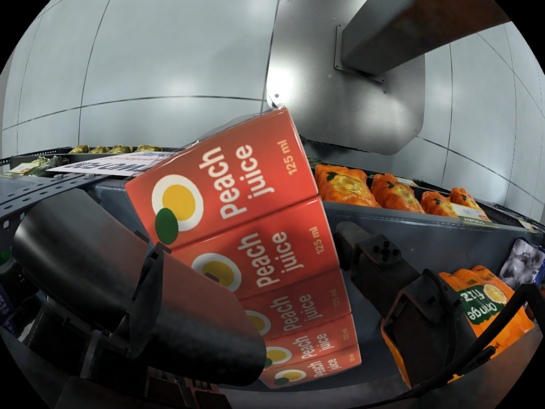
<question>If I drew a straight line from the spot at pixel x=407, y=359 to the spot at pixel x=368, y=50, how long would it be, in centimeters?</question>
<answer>57.3 centimeters</answer>
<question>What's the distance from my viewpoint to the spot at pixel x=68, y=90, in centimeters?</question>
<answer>78.4 centimeters</answer>
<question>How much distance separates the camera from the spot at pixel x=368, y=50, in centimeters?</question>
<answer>37.3 centimeters</answer>
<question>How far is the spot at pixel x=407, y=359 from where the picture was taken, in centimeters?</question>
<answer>6.8 centimeters</answer>
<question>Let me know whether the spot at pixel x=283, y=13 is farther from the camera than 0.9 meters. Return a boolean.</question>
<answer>false</answer>
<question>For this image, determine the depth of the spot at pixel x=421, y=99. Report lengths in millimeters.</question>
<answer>542 millimeters</answer>
